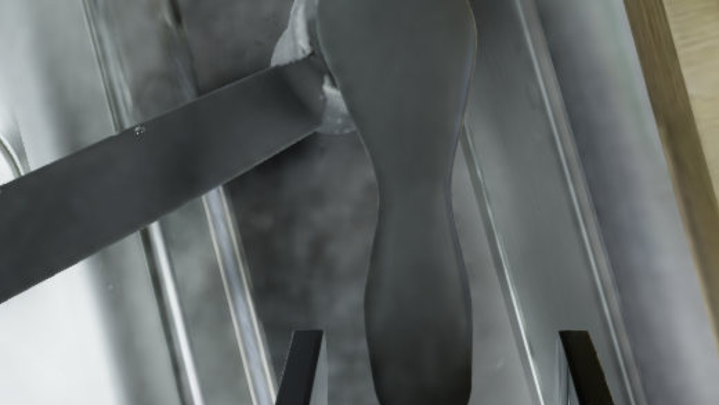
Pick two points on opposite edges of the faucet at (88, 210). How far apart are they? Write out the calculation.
True size ≈ 2.5 cm
Opposite edges: (60, 159), (108, 247)
Size in the image = √((108 − 60)² + (247 − 159)²) = 100 px
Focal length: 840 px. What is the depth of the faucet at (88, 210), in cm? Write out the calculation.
Depth = focal length × true size ÷ size in the image = 840 × 2.5 ÷ 100 = 21.0 cm
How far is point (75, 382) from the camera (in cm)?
39.7
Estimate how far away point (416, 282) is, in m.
0.181
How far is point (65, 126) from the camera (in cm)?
40.8
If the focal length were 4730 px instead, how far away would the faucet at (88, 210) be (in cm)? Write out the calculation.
Depth = focal length × true size ÷ size in the image = 4730 × 2.5 ÷ 100 = 118.2 cm
